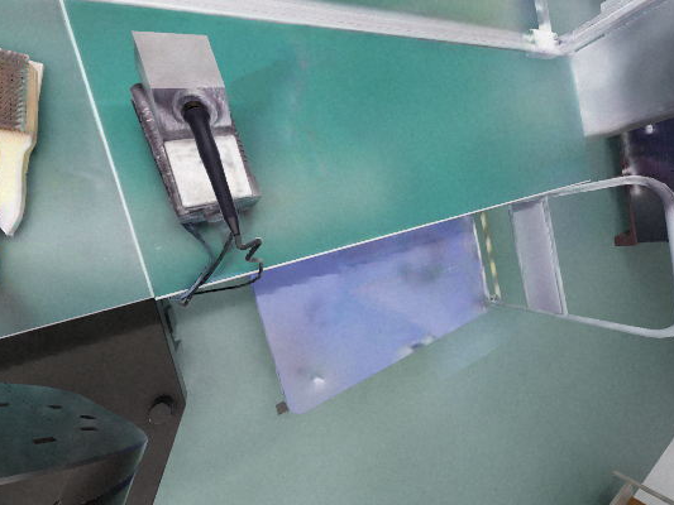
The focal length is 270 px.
what depth is the soldering station near 139,106 at
Answer in cm. -> 29 centimeters
Compute the depth of pixel 32,390 in camera coordinates. Answer in cm. -> 12 centimeters
How much depth separates pixel 239,86 from pixel 183,312? Answer in cm. -> 61 centimeters
What's the depth of pixel 157,76 in this frame? Answer in cm. -> 24 centimeters
